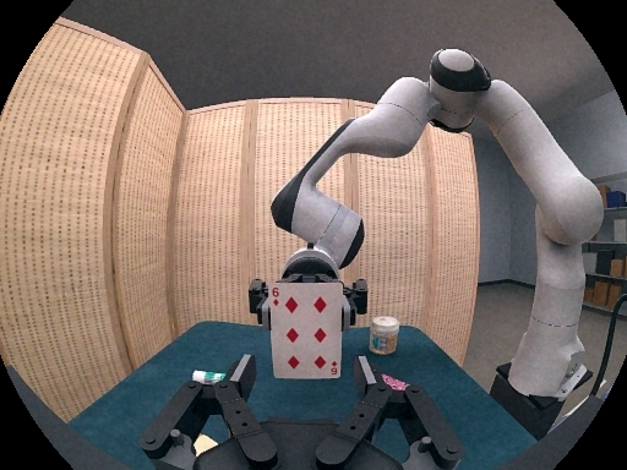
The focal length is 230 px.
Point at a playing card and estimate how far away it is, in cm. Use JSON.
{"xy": [294, 349], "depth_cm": 17.2}
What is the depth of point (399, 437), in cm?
22.9
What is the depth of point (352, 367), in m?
0.45
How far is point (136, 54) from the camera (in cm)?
50.4
